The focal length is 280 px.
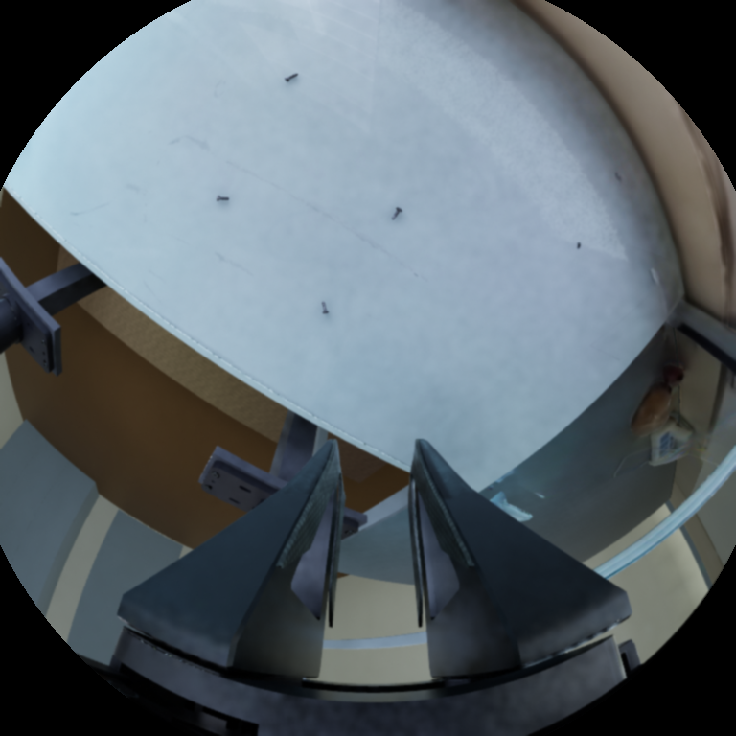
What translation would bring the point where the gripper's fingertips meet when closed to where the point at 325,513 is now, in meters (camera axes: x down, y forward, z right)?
(0.016, -0.014, -0.016)

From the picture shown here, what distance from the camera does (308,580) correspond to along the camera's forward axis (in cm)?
6.6

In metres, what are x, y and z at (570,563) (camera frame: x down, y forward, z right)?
(0.031, 0.029, 0.032)

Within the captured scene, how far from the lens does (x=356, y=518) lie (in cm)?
32.3

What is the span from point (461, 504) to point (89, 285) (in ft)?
1.792

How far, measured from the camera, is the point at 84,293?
0.910ft

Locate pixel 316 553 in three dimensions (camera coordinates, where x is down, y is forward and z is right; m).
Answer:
(0.057, 0.072, -0.016)

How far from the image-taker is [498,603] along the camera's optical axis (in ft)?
0.084

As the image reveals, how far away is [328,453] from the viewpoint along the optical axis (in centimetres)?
8.2

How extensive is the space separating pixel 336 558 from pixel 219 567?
0.052 m

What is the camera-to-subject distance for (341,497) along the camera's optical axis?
0.283 ft

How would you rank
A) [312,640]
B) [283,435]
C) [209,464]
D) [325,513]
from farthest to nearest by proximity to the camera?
1. [283,435]
2. [209,464]
3. [325,513]
4. [312,640]

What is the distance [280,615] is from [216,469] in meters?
0.275

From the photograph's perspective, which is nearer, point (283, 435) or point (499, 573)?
point (499, 573)

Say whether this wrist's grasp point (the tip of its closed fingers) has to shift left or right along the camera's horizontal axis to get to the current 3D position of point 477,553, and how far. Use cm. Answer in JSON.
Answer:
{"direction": "right", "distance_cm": 1.6}

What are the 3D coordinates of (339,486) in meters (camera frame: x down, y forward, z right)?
(0.039, 0.088, -0.009)

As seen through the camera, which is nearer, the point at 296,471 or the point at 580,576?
the point at 580,576

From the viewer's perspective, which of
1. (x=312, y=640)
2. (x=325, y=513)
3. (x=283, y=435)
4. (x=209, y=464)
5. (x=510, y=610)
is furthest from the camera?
(x=283, y=435)

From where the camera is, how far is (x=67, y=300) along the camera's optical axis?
240 millimetres

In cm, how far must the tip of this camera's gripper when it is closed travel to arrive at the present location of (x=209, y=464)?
26.1

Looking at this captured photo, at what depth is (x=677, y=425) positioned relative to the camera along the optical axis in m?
0.319

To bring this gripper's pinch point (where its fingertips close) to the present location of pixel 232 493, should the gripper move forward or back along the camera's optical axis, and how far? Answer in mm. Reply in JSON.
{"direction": "forward", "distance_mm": 185}

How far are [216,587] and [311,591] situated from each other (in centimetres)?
4.9

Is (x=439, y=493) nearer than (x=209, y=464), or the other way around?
(x=439, y=493)

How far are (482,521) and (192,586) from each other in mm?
52

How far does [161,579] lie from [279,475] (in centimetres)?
31.9

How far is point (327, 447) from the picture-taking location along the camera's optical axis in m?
0.088
